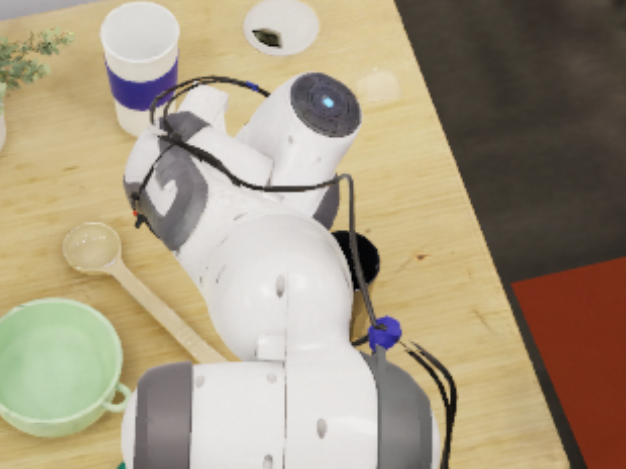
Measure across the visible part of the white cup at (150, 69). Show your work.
Actual size ≈ 7.9 cm
Edge pixels: (107, 69), (177, 69)
Apparent size = 177 - 107 = 70 px
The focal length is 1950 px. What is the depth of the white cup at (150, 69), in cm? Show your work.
Distance from the camera = focal length * actual size / apparent size = 1950 * 7.9 / 70 = 220.1 cm
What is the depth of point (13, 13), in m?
2.50
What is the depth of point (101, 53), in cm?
239.1
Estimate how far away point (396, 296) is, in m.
2.17
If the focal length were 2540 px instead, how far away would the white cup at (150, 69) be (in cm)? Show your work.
Distance from the camera = focal length * actual size / apparent size = 2540 * 7.9 / 70 = 286.7 cm
